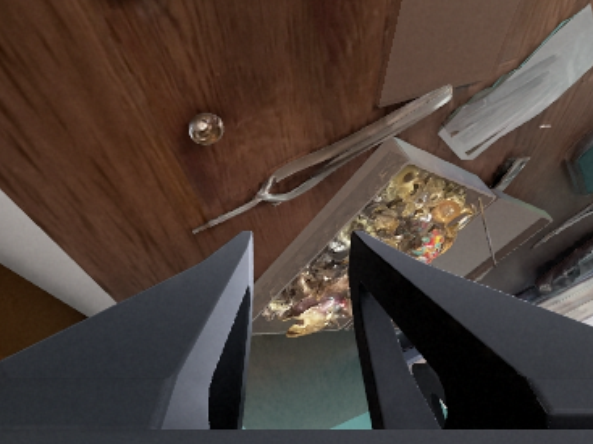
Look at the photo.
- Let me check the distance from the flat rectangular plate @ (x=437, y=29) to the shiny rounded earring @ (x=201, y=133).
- roughly 9.0 cm
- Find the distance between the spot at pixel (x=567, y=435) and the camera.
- roughly 3.8 cm
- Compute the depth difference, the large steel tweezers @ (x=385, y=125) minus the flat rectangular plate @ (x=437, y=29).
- roughly 2.8 cm
